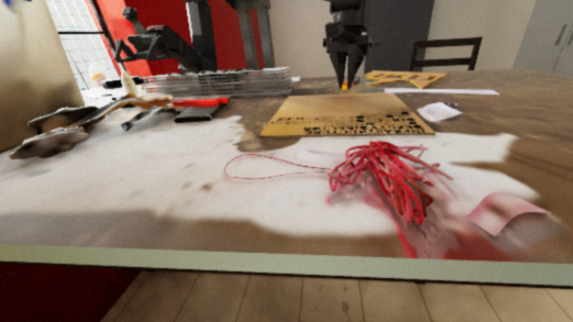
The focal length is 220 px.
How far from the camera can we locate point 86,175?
0.342 meters

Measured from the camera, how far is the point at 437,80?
0.679 m

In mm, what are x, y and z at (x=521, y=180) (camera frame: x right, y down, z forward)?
(260, 22, 213)

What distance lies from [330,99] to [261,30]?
0.741 m

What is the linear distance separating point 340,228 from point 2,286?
1231mm

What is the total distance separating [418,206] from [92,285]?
1.463 metres

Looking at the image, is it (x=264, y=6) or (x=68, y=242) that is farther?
(x=264, y=6)

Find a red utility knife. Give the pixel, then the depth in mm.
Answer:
[221, 101], 573 mm

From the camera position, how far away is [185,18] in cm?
174.0

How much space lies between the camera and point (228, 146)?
0.377 m

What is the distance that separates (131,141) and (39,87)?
23.7 centimetres

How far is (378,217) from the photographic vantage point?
19.8cm

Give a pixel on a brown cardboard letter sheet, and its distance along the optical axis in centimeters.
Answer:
[324, 111], 47.7 centimeters

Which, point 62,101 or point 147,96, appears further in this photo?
point 147,96

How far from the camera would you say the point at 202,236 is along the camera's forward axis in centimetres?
20.8

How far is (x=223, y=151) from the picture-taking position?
0.364 m

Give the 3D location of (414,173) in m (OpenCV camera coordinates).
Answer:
(0.135, 0.013, 0.215)

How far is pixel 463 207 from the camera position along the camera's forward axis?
0.193 meters

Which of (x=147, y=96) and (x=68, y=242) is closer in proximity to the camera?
(x=68, y=242)

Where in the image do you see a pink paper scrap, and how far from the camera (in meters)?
(511, 206), 0.175 meters
